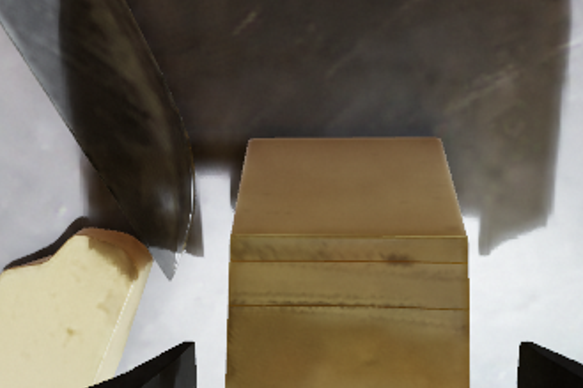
Q1. Left or right: which way must the jaws travel to line up with the knife at 50,0?
A1. left

Q2. Left or right: which way must the jaws travel to line up with the surface at 119,238?
A2. left

Q3. What's the along-axis gap between the gripper tips and the knife at 50,0?
A3. about 3.1 cm

Q4. How far must the end effector move forward until its tips are level with the surface at 119,238?
A4. about 3.3 cm

